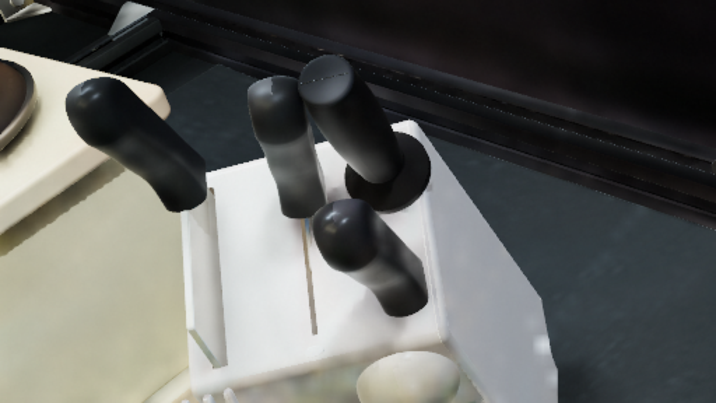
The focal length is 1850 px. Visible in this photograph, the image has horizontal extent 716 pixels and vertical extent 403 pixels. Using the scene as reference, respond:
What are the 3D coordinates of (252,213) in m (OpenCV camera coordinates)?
(-0.028, 0.003, 0.493)

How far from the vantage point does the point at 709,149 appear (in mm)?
658

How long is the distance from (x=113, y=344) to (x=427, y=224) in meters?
0.20

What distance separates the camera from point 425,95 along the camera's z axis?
76.9cm

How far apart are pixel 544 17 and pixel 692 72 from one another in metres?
0.08

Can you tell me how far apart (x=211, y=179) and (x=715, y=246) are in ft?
0.70

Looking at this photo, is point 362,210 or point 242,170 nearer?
point 362,210

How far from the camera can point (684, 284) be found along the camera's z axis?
0.63m

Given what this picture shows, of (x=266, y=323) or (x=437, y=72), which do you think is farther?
(x=437, y=72)

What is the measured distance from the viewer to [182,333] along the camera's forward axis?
0.66 metres

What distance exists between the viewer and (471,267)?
0.51 meters

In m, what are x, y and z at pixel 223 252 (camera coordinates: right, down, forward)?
(-0.036, 0.014, 0.491)

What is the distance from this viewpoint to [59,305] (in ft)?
2.05

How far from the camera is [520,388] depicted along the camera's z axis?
531 millimetres

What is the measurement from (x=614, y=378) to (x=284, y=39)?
1.088 ft

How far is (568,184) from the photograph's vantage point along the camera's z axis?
0.71 meters

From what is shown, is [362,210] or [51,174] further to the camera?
[51,174]
